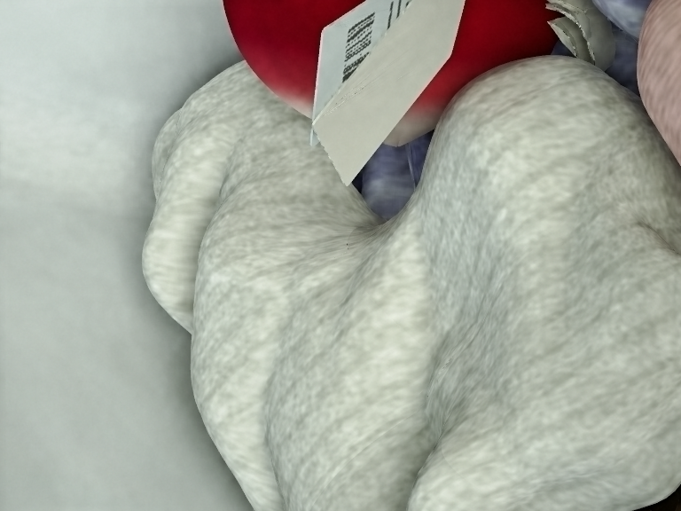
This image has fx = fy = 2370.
The scene depth at the spot at (492, 347) is 49 cm.
The distance between the lens and the spot at (119, 196) is 63 cm.
The camera sees the spot at (599, 435) at a depth of 46 cm.
The camera is separated from the spot at (563, 50) by 54 cm.
